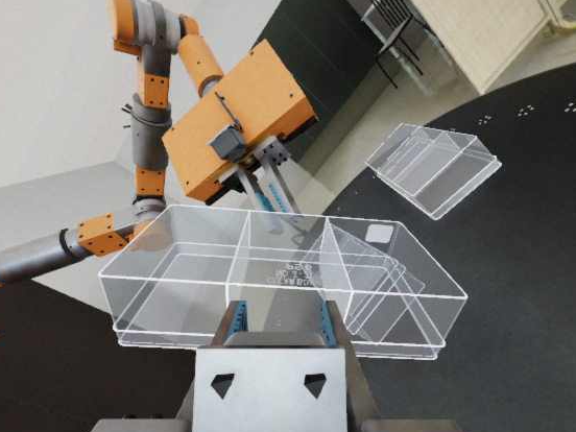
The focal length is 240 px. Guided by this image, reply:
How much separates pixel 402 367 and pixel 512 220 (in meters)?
0.194

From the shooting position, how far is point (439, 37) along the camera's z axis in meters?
1.278

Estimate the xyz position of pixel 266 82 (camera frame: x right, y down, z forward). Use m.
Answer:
(-0.021, -0.128, 0.243)

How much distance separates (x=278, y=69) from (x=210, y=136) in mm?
94

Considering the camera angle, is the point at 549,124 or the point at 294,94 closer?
the point at 294,94

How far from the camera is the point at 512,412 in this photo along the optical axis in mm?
169

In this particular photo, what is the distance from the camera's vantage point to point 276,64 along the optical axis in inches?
9.56

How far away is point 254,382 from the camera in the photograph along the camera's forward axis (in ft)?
0.138

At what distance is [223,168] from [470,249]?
0.934 feet

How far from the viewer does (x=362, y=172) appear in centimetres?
62.0

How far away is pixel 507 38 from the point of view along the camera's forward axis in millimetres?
1328

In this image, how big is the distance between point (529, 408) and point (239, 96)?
1.150 feet

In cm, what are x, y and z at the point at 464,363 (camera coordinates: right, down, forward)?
(15.8, 13.3, 21.0)

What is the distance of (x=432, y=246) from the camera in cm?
31.4

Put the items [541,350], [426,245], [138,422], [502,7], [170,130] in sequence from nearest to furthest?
[138,422] → [541,350] → [170,130] → [426,245] → [502,7]

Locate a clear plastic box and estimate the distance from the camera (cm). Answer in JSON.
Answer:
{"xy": [185, 264], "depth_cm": 14.1}

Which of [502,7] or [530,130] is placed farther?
[502,7]

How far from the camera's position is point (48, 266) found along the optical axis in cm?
42.8
